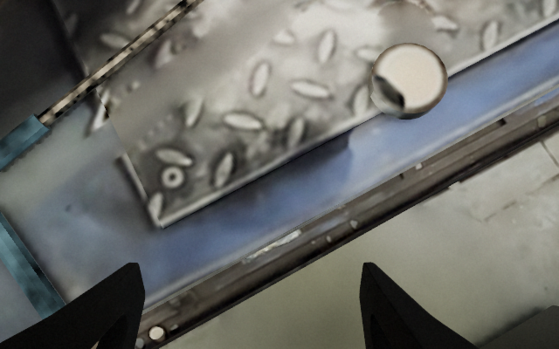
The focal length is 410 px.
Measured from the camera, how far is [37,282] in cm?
21.6

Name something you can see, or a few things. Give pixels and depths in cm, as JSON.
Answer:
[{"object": "round disc", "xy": [412, 84], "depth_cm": 23.2}]

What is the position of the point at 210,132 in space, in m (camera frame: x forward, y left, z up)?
(0.241, 0.041, 0.025)

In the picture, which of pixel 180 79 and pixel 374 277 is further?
pixel 180 79

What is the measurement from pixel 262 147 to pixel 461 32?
5.65 inches

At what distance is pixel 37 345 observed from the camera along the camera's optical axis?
76mm

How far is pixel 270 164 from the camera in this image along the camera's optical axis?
237 mm

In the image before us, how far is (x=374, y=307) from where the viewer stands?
10.6cm

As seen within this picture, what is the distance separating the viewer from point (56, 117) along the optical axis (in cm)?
23.8

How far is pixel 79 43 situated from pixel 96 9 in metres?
0.025

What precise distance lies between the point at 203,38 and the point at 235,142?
0.071 m

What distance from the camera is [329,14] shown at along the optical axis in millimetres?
256

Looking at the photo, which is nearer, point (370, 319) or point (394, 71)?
point (370, 319)

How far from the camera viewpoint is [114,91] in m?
0.247

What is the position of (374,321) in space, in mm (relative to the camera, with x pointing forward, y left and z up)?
(111, -26, -40)

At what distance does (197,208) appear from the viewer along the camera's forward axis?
0.232 metres

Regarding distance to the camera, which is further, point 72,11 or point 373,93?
point 72,11
